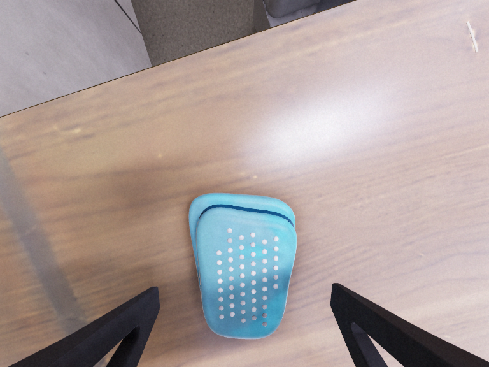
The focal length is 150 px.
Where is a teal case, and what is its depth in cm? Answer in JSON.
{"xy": [239, 304], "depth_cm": 8.6}
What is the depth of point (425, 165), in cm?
10.1
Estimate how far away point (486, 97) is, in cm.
9.6
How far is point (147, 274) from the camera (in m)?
0.110
